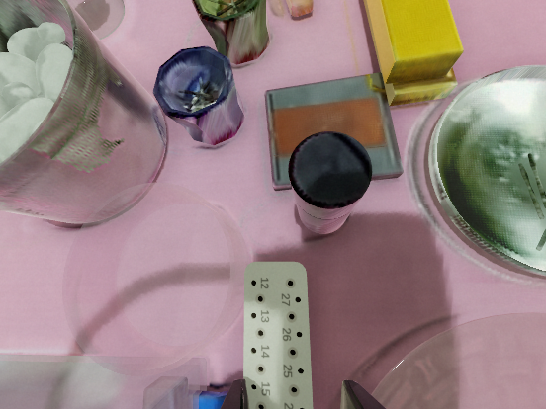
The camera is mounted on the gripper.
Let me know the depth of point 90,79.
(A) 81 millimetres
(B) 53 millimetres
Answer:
A
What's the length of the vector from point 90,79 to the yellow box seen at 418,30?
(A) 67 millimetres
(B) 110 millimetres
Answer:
B
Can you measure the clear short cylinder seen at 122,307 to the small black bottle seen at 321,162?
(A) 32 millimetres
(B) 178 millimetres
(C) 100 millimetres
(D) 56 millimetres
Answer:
C
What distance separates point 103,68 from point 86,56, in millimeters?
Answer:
9 millimetres.
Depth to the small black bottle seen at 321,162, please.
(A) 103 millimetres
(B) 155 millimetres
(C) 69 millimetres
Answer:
C
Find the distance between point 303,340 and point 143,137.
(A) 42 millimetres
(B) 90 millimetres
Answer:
B
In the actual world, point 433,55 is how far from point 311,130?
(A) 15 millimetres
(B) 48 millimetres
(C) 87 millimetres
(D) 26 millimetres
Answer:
B
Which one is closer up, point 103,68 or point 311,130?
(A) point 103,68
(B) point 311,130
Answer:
A
